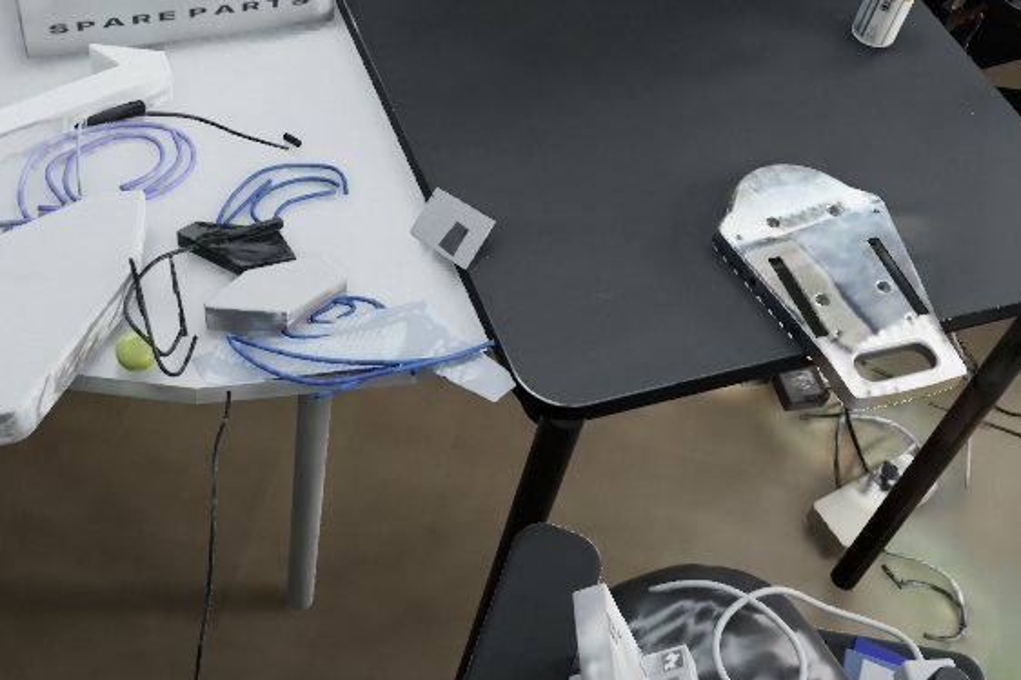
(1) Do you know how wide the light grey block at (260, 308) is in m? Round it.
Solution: 0.06 m
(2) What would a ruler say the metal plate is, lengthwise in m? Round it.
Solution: About 0.28 m, I think.
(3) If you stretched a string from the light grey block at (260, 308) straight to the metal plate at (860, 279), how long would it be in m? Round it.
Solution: It's about 0.56 m.
